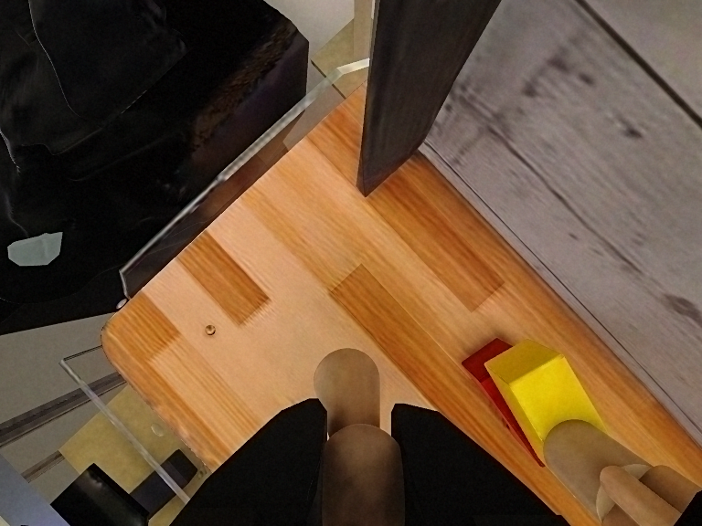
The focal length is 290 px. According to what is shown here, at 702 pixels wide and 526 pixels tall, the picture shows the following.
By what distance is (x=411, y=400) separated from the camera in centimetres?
19.0

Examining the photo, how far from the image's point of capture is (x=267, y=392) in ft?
0.630

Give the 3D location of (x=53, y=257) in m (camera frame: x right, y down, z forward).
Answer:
(-0.261, -0.005, 0.251)

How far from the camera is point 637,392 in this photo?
18.6 centimetres

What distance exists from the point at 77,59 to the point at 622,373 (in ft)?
1.302

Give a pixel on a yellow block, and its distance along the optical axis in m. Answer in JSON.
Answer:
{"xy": [530, 396], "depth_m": 0.130}

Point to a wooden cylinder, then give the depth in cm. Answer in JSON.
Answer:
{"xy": [573, 446], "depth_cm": 11.7}

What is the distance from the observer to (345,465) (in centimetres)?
5.1

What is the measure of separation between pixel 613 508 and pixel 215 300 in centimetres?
21.3

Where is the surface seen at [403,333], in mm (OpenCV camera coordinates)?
(35, 47, 190)

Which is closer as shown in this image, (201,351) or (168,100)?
(201,351)

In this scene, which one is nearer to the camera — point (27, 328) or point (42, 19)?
point (42, 19)

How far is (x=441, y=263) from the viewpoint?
0.621 ft

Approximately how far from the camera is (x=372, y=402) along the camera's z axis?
0.080 metres

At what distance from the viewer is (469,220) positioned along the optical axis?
0.189 meters

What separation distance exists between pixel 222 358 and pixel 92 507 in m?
0.160

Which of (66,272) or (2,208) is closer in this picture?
(2,208)

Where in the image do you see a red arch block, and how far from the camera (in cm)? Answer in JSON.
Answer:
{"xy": [473, 369], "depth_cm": 17.1}

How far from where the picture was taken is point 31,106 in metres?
0.194

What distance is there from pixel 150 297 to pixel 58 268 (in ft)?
0.570
